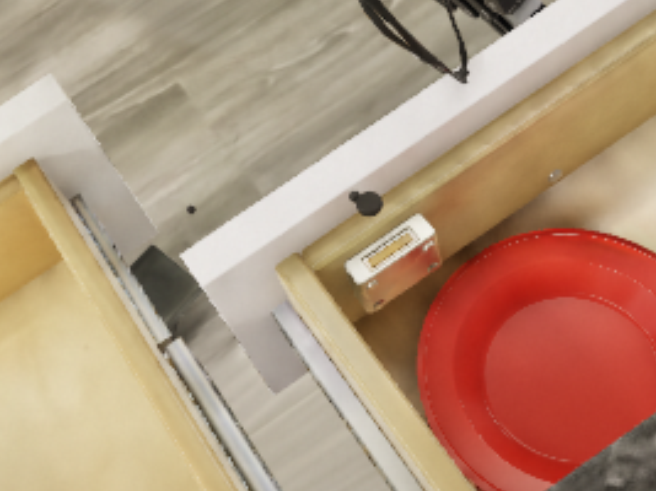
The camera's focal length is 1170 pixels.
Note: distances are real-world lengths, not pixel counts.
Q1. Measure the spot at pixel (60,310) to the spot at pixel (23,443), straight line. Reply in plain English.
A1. As the crow flies, the spot at pixel (60,310) to the spot at pixel (23,443) is 7.0 cm.

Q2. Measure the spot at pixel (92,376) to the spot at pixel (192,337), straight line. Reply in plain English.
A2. As the crow flies, the spot at pixel (92,376) to the spot at pixel (192,337) is 77.3 cm.

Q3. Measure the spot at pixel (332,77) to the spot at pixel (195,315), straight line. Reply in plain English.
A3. As the crow flies, the spot at pixel (332,77) to the spot at pixel (195,315) is 34.9 cm.

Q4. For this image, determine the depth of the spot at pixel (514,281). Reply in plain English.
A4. Seen from the camera, the spot at pixel (514,281) lies at a depth of 55.6 cm.

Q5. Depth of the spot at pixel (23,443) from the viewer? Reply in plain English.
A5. From the look of it, the spot at pixel (23,443) is 58.0 cm from the camera.

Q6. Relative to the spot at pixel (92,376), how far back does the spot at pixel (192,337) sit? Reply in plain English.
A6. The distance from the camera to the spot at pixel (192,337) minus the distance to the spot at pixel (92,376) comes out to 77.1 cm.

